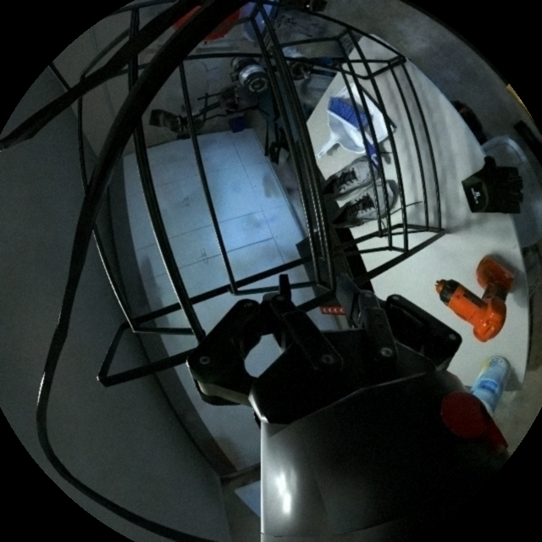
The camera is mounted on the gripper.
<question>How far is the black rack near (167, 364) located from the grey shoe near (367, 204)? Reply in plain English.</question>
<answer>Straight-line distance, the black rack near (167, 364) to the grey shoe near (367, 204): 674mm.</answer>
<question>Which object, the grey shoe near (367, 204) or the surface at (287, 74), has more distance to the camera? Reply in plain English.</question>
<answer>Between the grey shoe near (367, 204) and the surface at (287, 74), the more distant from the lens is the grey shoe near (367, 204).</answer>
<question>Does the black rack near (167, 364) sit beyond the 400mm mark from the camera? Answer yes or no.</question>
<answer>No</answer>
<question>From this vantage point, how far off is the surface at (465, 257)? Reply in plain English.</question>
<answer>The camera is separated from the surface at (465, 257) by 397mm.</answer>
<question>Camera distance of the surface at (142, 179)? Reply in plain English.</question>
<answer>The surface at (142, 179) has a depth from the camera of 167mm.</answer>
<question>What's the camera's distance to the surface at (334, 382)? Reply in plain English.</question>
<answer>The estimated depth of the surface at (334, 382) from the camera is 67mm.</answer>
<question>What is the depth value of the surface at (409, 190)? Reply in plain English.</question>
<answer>From the look of it, the surface at (409, 190) is 505mm from the camera.</answer>
